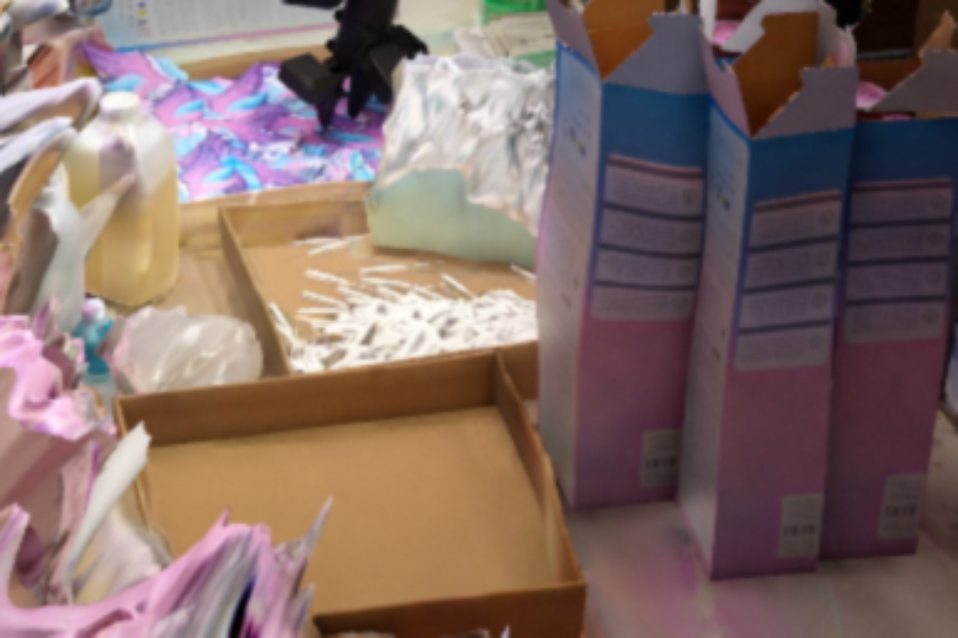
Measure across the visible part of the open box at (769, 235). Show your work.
Physical span ≈ 47.9 cm
Edge pixels: (753, 577), (780, 12)
Span in the image = √((780 - 753)² + (577 - 12)²) = 566 px
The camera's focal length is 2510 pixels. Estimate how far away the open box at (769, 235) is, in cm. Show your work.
Depth = focal length · physical span / span in the image = 2510 · 47.9 / 566 = 212.4 cm
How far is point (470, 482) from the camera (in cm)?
226.1
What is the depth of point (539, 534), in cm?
218.7
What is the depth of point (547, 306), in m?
2.21
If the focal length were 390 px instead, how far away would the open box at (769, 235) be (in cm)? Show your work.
Depth = focal length · physical span / span in the image = 390 · 47.9 / 566 = 33.0 cm
